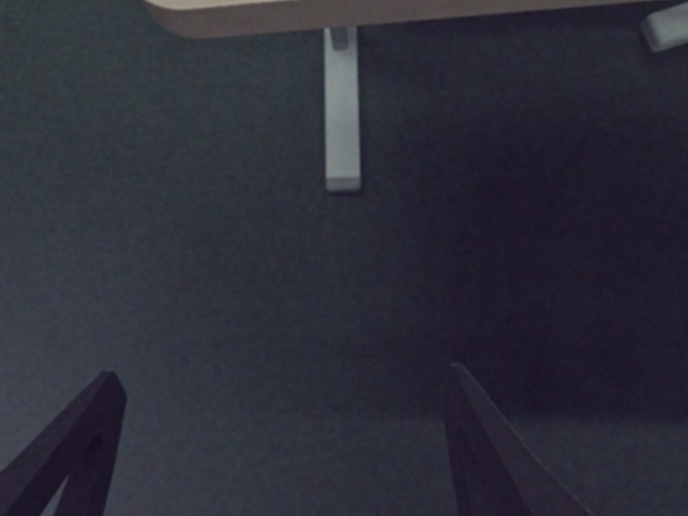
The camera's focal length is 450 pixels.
The 3D distance between pixel (122, 345) and pixel (226, 271) comes to 22.8 centimetres.
The distance from the camera to pixel (498, 148) is 78.1 centimetres.
Pixel (122, 345) sits 77.5 centimetres from the camera.
The image puts pixel (226, 271) at a depth of 78.1 centimetres.
Checking pixel (427, 218) against pixel (90, 421), the farther from the camera turns out to be pixel (427, 218).
In the real scene, pixel (498, 148) and pixel (687, 46) are separated by 35.8 centimetres, point to point.
Pixel (77, 261) lies at roughly 80.1 centimetres from the camera.
The range from the camera to pixel (687, 46) is 78.5 centimetres.
